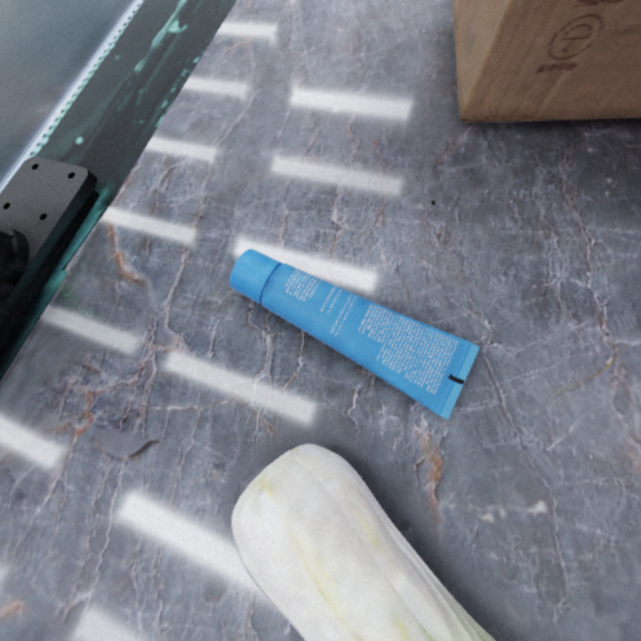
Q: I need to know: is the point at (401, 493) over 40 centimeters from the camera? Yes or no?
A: No.
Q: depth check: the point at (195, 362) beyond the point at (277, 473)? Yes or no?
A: Yes.
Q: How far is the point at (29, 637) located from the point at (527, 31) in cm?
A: 42.0
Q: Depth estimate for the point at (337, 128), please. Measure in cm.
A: 23.2
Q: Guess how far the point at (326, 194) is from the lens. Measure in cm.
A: 21.7
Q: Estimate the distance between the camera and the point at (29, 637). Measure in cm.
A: 15.9
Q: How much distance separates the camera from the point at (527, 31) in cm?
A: 16.7
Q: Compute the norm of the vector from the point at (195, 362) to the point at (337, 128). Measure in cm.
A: 20.8
